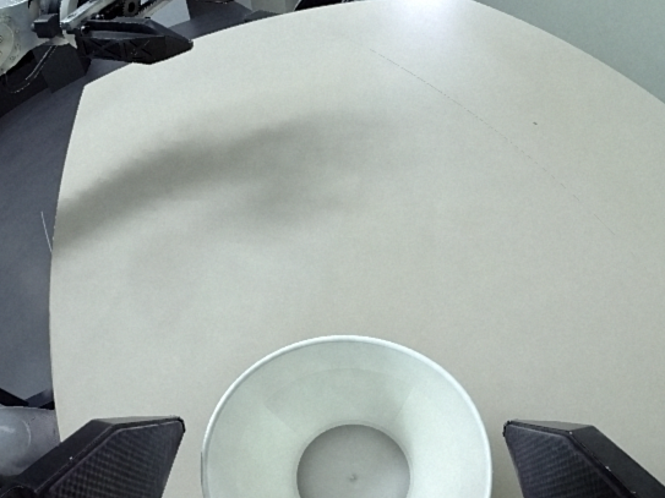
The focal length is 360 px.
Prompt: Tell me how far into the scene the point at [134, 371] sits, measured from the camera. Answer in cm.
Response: 17.8

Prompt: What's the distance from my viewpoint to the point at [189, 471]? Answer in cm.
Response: 14.4

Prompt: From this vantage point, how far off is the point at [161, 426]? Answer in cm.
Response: 7.2

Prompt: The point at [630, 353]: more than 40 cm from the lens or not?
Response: no

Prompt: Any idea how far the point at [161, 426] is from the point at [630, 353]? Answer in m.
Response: 0.236

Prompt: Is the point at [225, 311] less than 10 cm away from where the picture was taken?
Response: no

